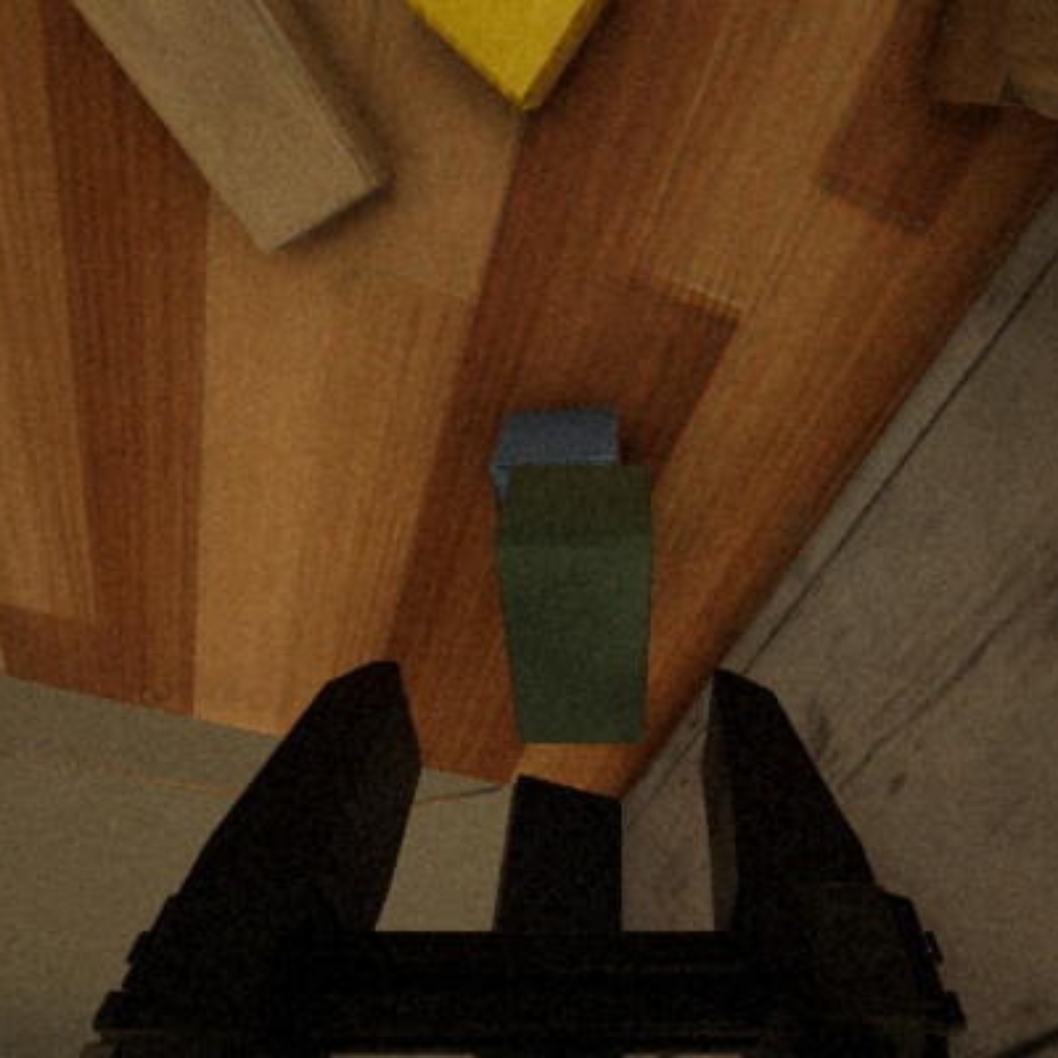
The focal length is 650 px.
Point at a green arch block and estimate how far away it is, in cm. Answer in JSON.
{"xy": [588, 517], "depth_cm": 12.4}
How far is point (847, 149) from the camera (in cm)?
13.3
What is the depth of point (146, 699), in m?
0.232
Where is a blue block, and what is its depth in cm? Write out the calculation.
Position in the image: (577, 424)
Edge pixels: (489, 466), (618, 447)
Size in the image = sqrt((618 - 489)**2 + (466 - 447)**2) = 130 px
True size ~ 2.9 cm
Distance from the camera = focal length * true size / size in the image = 650 * 2.9 / 130 = 14.5 cm
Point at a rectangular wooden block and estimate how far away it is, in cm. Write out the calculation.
Position in the image: (242, 133)
Edge pixels: (174, 134), (310, 31)
Size in the image = sqrt((310 - 174)**2 + (134 - 31)**2) = 171 px
True size ~ 3.1 cm
Distance from the camera = focal length * true size / size in the image = 650 * 3.1 / 171 = 11.8 cm
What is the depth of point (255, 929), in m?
0.073
